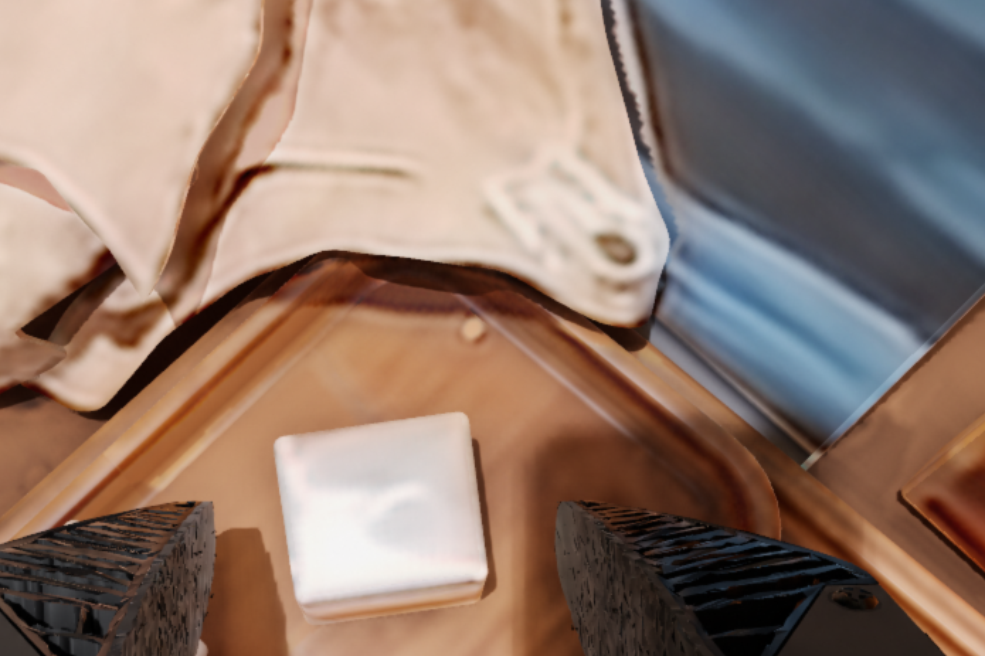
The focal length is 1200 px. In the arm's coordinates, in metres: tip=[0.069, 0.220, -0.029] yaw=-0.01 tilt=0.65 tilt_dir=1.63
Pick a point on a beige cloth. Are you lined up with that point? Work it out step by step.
Beige cloth: pixel (116, 111)
Going straight down, the gripper lands at: (387, 547)
Error right in the image ≈ -0.042 m
Error up in the image ≈ 0.063 m
Image right, in the arm's axes = (cos(yaw), sin(yaw)) = (cos(-0.01), sin(-0.01)) = (1.000, -0.010)
Image up, in the arm's axes = (-sin(yaw), cos(yaw)) = (0.010, 1.000)
Move = error right · image right + error up · image up = -0.042 · (1.000, -0.010) + 0.063 · (0.010, 1.000) = (-0.041, 0.063) m
New position = tip + move = (0.069, 0.220) + (-0.041, 0.063) = (0.028, 0.283) m
Length of the move = √((-0.041)² + 0.063²) = 0.075 m
Lined up (within 0.02 m)? 0.075 ≥ 0.02, so no
